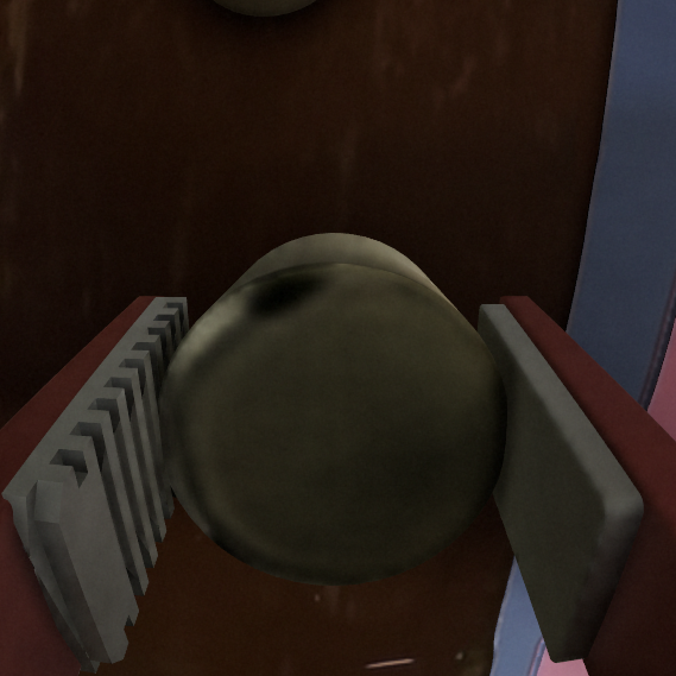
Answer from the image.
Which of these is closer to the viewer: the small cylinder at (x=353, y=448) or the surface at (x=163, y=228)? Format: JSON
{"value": "small cylinder at (x=353, y=448)"}

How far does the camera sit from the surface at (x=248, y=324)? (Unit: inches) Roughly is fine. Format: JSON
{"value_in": 2}

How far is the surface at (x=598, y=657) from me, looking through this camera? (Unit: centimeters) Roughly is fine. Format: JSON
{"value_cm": 4}

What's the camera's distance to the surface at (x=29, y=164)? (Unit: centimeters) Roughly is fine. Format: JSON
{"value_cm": 12}

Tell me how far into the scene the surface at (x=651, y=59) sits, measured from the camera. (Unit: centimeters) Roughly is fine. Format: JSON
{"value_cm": 12}

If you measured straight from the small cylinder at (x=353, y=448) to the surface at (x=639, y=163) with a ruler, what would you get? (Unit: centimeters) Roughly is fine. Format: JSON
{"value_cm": 11}

